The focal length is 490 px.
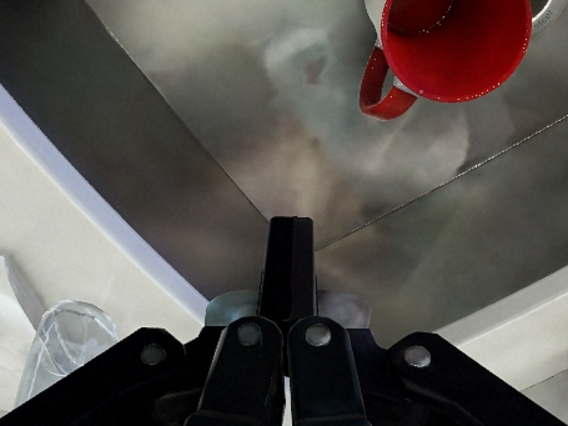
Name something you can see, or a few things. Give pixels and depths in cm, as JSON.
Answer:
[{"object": "red white mug", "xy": [440, 6], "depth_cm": 33.0}]

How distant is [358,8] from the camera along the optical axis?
1.104 ft

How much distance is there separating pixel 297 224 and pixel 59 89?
8.18 inches

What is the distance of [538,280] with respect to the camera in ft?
0.942

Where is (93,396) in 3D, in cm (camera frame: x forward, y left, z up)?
(8.0, 3.4, -3.3)

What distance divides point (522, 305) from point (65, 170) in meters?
0.279

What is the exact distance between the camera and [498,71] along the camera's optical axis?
25.8cm

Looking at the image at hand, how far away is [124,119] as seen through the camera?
0.313 m

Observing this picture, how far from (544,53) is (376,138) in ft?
0.525

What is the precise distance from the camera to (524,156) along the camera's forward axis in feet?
1.215

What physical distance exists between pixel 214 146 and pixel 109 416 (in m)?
0.334

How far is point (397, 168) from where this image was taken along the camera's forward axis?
409 mm

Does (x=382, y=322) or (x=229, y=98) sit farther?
(x=229, y=98)

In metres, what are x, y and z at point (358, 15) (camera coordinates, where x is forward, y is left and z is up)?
(0.340, -0.055, 0.146)

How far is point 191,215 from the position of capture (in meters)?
0.334

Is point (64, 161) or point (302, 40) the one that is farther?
point (302, 40)

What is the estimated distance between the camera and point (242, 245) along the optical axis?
1.243ft

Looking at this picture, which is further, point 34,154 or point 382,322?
point 382,322
